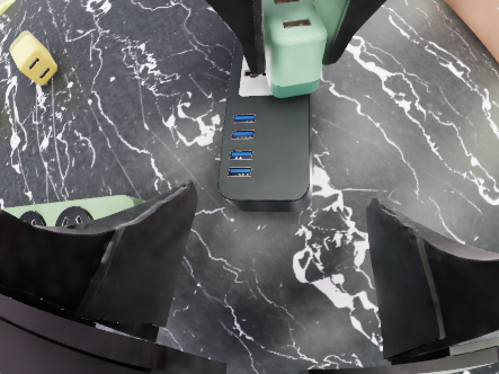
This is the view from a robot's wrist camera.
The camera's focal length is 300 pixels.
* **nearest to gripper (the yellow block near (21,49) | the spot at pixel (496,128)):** the spot at pixel (496,128)
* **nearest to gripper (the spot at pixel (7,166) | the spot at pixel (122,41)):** the spot at pixel (122,41)
